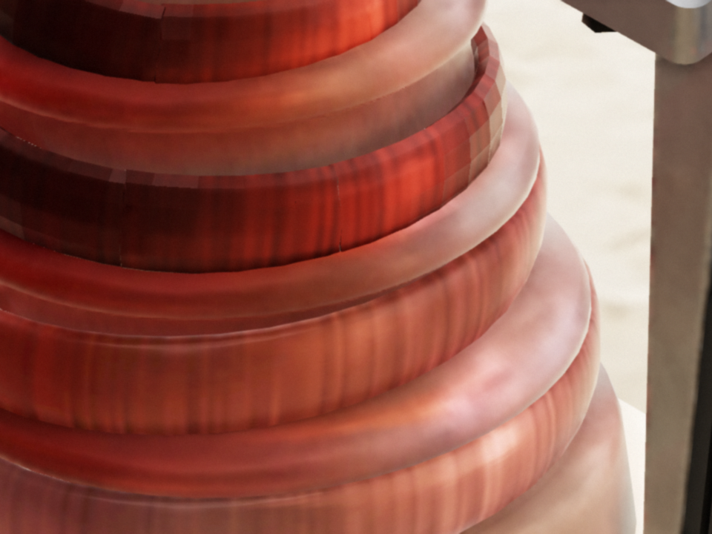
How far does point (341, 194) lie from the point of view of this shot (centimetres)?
57.8 centimeters

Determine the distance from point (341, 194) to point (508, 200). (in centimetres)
4.0 centimeters

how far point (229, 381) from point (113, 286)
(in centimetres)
2.7 centimeters

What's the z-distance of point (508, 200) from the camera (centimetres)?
60.4 centimeters

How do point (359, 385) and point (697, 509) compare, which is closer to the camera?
point (697, 509)

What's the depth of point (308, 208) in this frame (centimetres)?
57.7 centimeters

